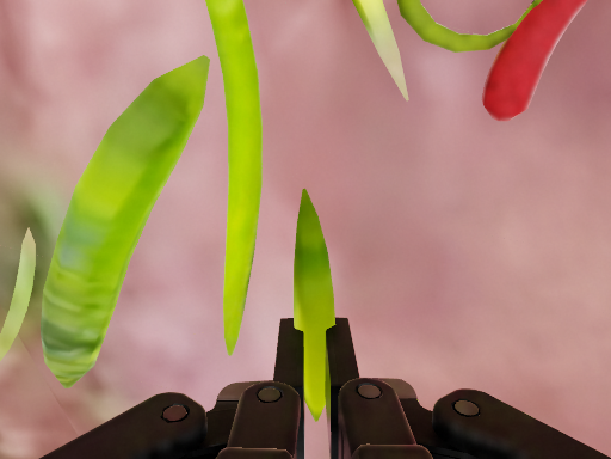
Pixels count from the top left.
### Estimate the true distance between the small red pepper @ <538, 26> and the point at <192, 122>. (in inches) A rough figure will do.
~5 inches

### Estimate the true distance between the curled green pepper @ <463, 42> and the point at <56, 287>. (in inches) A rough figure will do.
~7 inches

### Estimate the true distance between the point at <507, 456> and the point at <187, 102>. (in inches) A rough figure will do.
~6 inches

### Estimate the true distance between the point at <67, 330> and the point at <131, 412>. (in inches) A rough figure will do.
~5 inches

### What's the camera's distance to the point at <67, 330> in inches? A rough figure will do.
~8 inches

